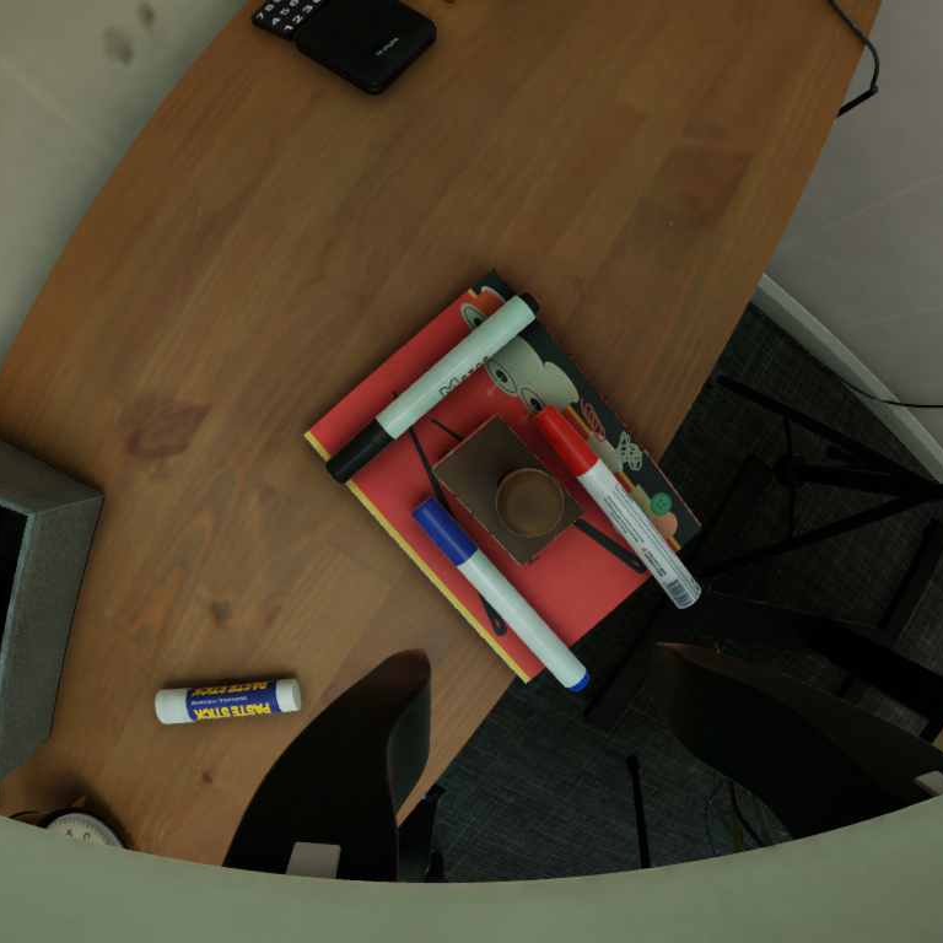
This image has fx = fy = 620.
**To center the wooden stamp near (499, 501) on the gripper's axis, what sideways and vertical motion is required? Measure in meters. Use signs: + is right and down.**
-0.002, -0.035

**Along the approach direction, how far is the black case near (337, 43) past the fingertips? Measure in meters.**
0.155

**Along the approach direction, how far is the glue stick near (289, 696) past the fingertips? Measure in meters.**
0.160

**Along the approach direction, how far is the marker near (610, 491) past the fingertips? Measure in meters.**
0.148

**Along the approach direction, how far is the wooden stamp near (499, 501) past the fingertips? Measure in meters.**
0.090

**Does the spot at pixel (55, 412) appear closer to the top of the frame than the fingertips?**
yes

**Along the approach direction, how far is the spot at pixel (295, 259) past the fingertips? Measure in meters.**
0.172

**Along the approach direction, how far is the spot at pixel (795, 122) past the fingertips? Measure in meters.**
0.170

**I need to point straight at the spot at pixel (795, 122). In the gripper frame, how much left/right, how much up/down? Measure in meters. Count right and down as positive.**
0.210, -0.271

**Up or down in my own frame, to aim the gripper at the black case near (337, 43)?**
up

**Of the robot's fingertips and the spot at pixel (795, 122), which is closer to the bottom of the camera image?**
the robot's fingertips

